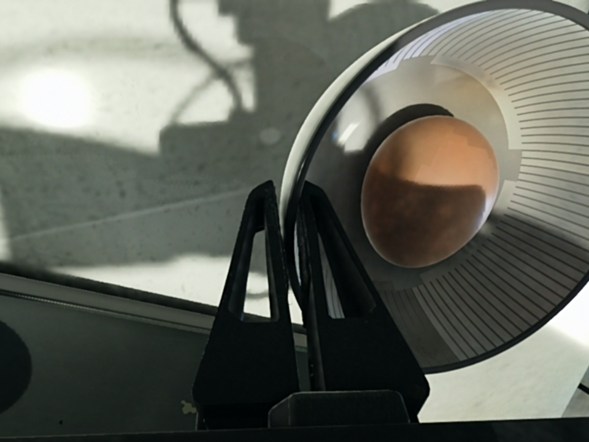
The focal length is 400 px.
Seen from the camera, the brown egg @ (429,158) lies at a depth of 127 mm.
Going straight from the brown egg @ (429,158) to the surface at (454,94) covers 43 mm.
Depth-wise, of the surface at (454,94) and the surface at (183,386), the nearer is the surface at (454,94).
